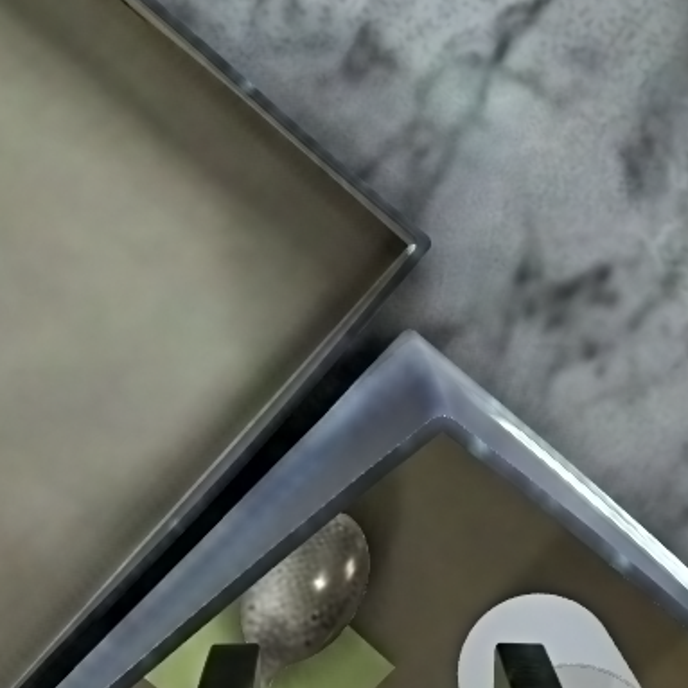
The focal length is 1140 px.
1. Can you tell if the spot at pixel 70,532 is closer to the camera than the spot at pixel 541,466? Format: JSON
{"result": false}
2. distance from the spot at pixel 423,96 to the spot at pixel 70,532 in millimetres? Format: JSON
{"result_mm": 151}
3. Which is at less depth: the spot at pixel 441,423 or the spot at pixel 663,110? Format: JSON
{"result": "spot at pixel 441,423"}
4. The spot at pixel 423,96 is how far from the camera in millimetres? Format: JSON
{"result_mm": 298}
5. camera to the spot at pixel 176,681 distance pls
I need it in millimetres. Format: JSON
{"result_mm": 317}
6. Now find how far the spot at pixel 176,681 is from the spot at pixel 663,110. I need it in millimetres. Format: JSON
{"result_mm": 203}
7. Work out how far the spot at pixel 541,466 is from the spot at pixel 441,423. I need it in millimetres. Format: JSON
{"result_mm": 37}
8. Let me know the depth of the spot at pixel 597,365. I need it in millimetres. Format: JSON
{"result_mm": 308}
